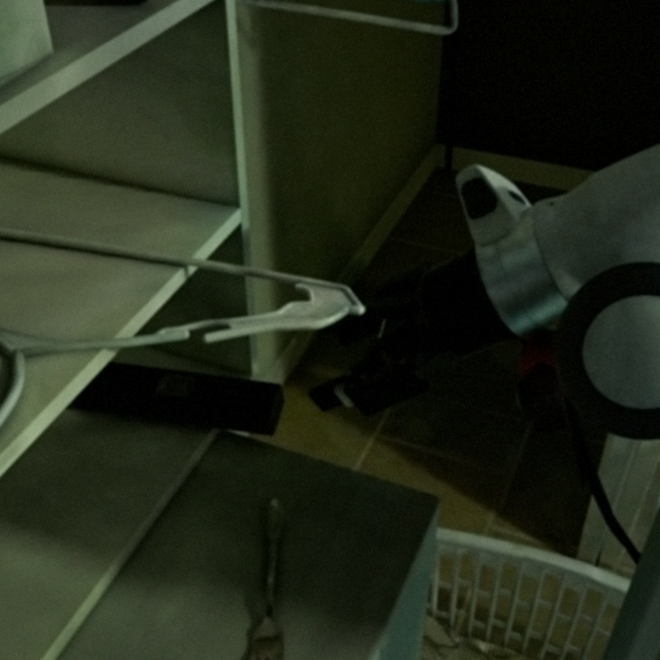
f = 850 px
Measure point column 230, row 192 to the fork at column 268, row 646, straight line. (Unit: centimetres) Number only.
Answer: 35.9
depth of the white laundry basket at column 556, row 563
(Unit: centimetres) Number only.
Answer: 133.0
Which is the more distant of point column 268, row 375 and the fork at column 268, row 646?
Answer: point column 268, row 375
